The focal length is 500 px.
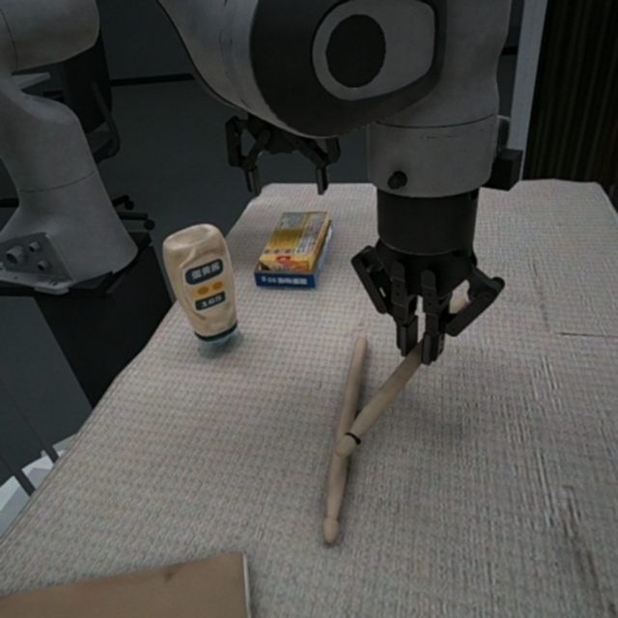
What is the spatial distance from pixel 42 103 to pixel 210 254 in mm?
338

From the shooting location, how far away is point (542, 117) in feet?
3.511

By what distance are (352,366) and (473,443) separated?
0.461 ft

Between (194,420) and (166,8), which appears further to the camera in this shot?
(194,420)

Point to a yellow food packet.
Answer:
[284,242]

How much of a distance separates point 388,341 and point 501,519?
0.232m

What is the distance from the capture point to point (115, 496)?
445mm

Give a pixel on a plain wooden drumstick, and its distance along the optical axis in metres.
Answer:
(348,415), 0.470 metres

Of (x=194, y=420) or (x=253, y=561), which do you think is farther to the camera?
(x=194, y=420)

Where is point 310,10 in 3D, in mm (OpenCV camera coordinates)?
(1, -138, 230)

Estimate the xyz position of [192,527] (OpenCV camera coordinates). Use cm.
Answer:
(-9.6, 18.1, 41.2)

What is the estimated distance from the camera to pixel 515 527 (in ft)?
1.255

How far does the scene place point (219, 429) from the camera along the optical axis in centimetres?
49.5

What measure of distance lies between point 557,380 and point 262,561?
1.080 feet

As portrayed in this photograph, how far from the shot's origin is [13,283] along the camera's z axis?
0.750m

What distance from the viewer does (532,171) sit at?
1145mm

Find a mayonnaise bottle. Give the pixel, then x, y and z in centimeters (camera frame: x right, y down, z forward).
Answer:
[186, 261], at (-12.3, -4.8, 50.3)

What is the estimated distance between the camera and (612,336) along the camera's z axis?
54.0 cm

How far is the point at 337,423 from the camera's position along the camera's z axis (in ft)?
1.590

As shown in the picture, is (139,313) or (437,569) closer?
(437,569)
